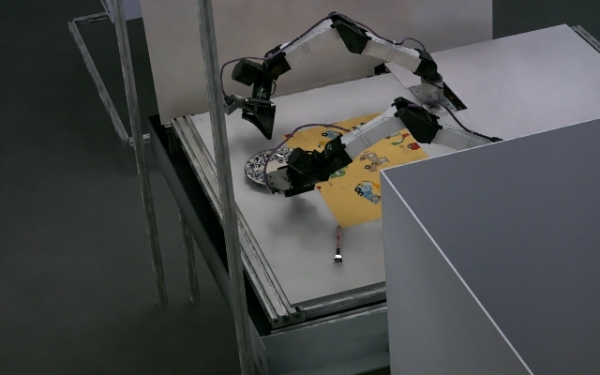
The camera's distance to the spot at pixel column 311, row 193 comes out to 4.39 m.
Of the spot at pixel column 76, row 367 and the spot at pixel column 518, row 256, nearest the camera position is the spot at pixel column 518, row 256.
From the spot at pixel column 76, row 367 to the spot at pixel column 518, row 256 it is 2.49 m.
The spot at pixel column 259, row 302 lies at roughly 4.22 m from the camera.
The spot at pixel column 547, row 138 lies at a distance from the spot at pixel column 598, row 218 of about 0.23 m.
